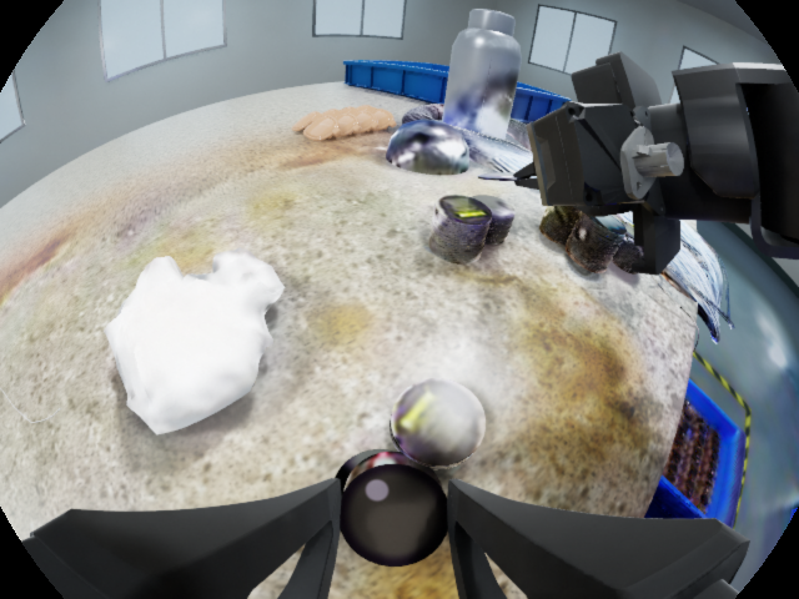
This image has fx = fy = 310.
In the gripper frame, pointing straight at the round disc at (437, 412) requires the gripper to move up.
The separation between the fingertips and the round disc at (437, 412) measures 0.049 m.
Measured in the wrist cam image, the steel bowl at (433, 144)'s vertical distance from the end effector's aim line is 0.233 m up.
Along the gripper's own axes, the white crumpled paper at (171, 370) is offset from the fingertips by 0.091 m left, 0.032 m up and 0.019 m forward.
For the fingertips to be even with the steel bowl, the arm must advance 0.212 m.
